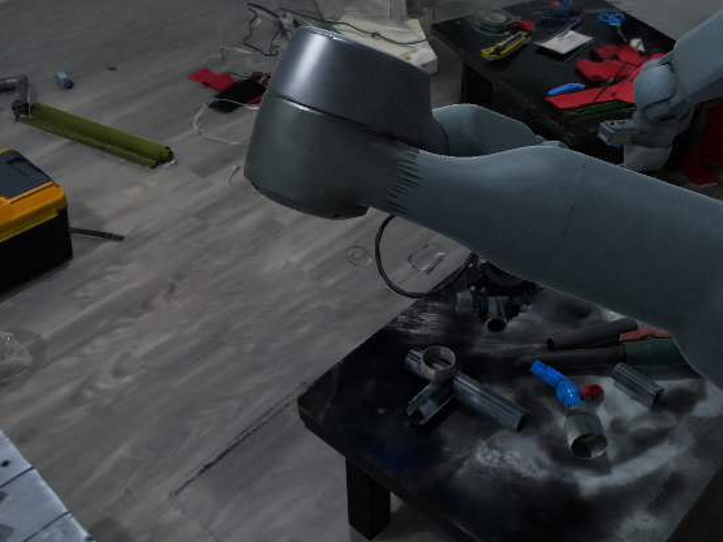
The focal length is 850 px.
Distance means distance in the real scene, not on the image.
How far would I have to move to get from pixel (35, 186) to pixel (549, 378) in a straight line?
Roughly 42 in
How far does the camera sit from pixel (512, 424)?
Roughly 41 in
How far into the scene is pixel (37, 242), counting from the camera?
Roughly 67 in
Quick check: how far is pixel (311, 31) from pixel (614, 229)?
Roughly 9 in
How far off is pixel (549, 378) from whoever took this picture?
Roughly 44 in
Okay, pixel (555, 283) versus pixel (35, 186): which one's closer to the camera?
Pixel (555, 283)
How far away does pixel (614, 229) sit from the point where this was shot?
Roughly 20 in
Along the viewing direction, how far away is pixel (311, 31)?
Roughly 20 in
